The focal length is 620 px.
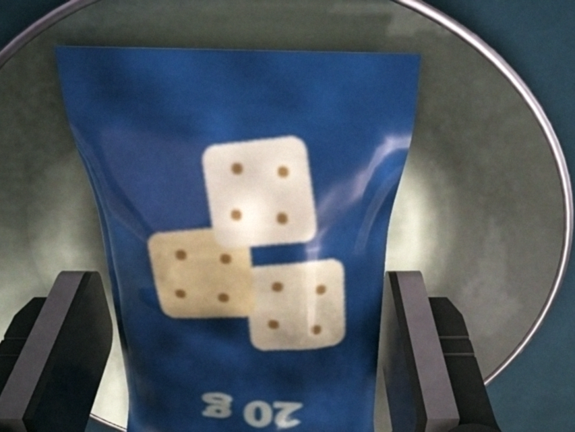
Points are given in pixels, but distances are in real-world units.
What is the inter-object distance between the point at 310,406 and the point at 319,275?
0.109 feet

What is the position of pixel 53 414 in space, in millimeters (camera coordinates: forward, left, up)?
(105, 39, -33)

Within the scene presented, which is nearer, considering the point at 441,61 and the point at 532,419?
the point at 441,61

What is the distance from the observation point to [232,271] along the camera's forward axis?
0.351 ft

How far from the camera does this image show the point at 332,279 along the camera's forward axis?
4.23 inches

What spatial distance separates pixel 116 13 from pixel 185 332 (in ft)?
0.192

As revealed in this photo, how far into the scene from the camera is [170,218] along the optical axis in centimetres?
10.6

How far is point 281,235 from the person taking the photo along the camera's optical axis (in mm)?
104

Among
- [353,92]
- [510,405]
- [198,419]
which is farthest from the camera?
[510,405]

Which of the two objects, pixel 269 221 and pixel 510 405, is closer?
pixel 269 221

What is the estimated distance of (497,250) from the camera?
0.140 metres

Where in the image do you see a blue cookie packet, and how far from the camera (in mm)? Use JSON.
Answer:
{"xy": [207, 275], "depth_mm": 108}

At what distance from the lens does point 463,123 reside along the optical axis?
0.121 m

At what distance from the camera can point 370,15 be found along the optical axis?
105 millimetres

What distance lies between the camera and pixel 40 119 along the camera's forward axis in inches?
4.75

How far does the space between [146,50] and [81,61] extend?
1.2 centimetres

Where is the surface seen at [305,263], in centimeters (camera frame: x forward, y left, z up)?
(10.5, -0.3, -0.8)

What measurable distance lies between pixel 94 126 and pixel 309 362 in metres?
0.058
